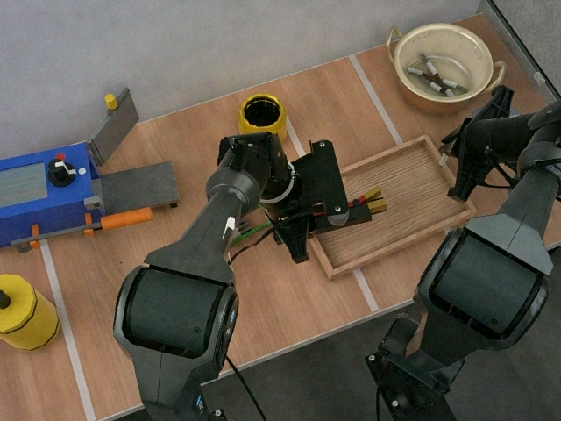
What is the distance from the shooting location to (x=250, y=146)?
2.391 ft

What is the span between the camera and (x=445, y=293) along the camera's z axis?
0.56 meters

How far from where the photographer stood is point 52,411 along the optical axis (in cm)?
92.7

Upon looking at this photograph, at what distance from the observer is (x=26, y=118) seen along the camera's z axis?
3.339 feet

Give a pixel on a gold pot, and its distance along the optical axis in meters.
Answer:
(452,58), 1.178 meters

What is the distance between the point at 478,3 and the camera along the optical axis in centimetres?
120.6

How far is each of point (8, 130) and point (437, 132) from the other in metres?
0.70

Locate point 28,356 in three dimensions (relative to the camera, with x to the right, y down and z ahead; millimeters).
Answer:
(-371, 215, 961)

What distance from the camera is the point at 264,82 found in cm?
116.7

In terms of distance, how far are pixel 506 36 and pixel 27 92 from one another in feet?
2.72

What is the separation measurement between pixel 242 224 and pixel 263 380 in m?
0.76

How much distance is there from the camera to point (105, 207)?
101.9cm

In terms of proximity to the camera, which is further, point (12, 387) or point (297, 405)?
point (297, 405)

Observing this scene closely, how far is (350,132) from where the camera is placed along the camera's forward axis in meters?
1.12

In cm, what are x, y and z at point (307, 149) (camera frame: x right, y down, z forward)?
(4.5, -10.3, 110.8)

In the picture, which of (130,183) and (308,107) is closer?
(130,183)

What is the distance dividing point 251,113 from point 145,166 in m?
0.20

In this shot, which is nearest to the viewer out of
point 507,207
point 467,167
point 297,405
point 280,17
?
point 507,207
